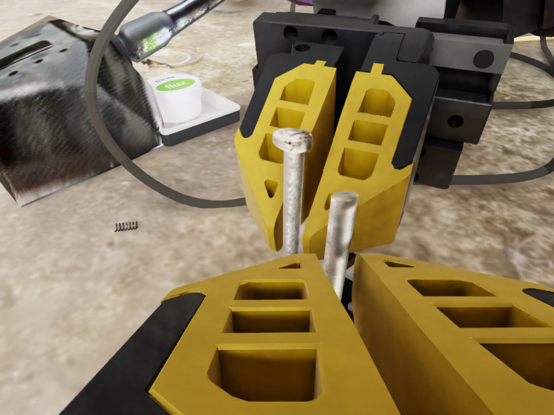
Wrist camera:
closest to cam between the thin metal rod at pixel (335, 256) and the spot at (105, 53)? The thin metal rod at pixel (335, 256).
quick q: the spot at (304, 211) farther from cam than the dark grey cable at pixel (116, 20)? No.
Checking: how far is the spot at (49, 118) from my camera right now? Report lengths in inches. Around 8.3 inches.
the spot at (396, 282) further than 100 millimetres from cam No.
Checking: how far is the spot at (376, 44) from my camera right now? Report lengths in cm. Around 13.3 centimetres.
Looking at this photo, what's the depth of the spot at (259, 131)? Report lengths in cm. Around 13.0 centimetres.
